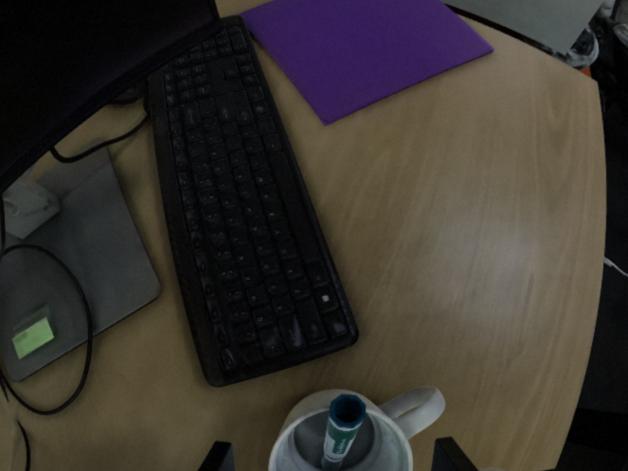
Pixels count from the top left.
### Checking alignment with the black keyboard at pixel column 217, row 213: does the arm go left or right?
For the black keyboard at pixel column 217, row 213, it's left.

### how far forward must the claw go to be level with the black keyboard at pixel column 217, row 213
17.2 cm from the fingertips.

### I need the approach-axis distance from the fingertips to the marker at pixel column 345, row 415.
Around 5.0 cm forward.

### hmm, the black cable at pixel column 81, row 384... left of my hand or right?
That's left.

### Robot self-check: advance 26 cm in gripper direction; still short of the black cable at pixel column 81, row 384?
no

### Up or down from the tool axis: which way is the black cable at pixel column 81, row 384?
It's down.

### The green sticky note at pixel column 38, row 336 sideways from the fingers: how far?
Probably 31.0 cm to the left.

